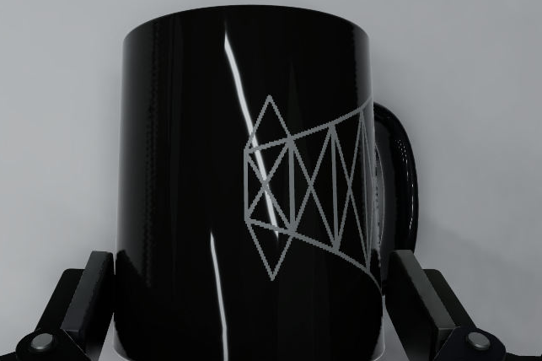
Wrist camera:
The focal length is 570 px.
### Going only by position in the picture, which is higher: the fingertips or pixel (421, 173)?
Pixel (421, 173) is higher in the picture.

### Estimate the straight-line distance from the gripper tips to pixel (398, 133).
I estimate 7.9 cm.

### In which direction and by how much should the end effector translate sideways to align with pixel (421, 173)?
Best guess: 7.6 cm to the right.

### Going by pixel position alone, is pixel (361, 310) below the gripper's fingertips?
Yes.

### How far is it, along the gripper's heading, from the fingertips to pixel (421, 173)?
Pixel (421, 173): 5.5 cm.

